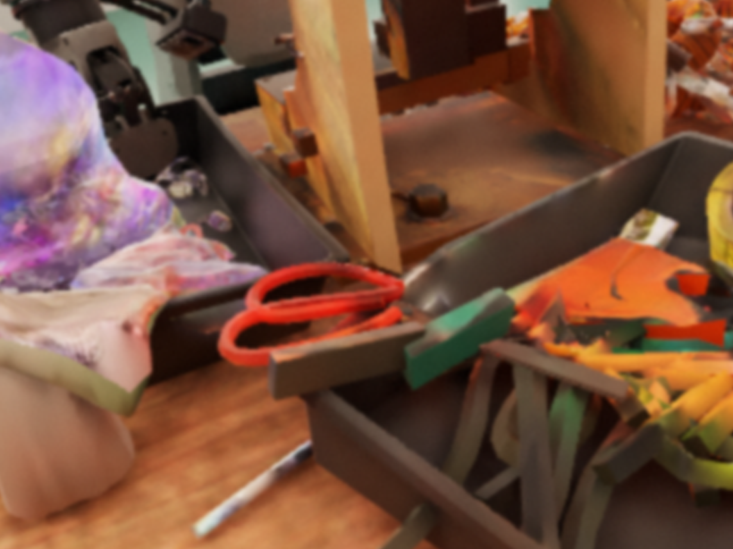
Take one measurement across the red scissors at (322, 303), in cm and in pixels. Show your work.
True size ≈ 9.1 cm
Edge pixels: (222, 330), (403, 283)
Size in pixels = √((403 - 222)² + (330 - 283)²) = 187 px
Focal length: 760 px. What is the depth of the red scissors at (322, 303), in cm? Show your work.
Distance = focal length · true size / size in pixels = 760 · 9.1 / 187 = 37.0 cm
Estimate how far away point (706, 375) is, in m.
0.337
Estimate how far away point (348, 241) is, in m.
0.535
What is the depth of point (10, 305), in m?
0.350
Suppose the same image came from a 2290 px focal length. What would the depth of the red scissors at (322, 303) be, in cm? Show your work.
Distance = focal length · true size / size in pixels = 2290 · 9.1 / 187 = 111.4 cm
